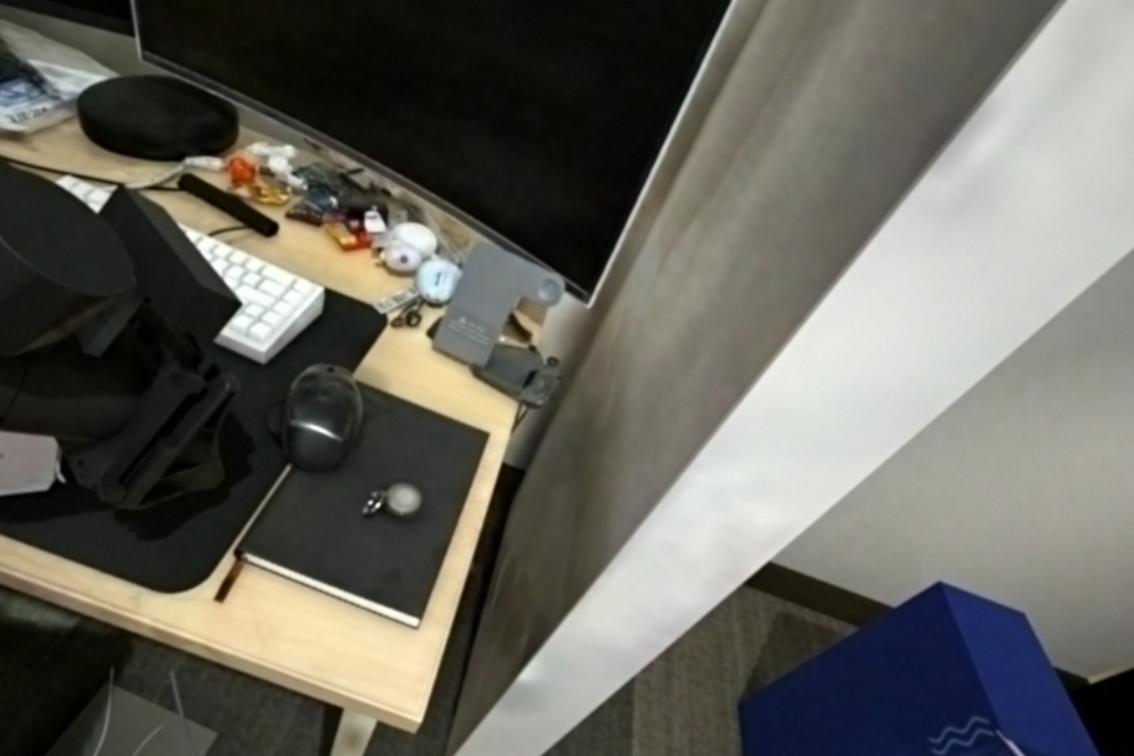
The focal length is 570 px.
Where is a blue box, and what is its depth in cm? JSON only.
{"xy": [988, 698], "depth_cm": 77.3}
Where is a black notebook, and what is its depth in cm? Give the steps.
Location: (350, 554)
Endpoints: (276, 486), (447, 554)
Apparent size = √((447 - 276)² + (554 - 486)²) = 184 px
Actual size ≈ 14.9 cm
Distance = focal length · actual size / apparent size = 570 · 14.9 / 184 = 46.2 cm
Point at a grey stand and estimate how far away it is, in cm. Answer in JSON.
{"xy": [486, 282], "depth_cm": 63.8}
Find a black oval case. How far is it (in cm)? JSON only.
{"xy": [122, 117], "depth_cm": 74.6}
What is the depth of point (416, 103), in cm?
66.6
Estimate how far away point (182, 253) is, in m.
0.274
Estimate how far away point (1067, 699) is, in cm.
81.2
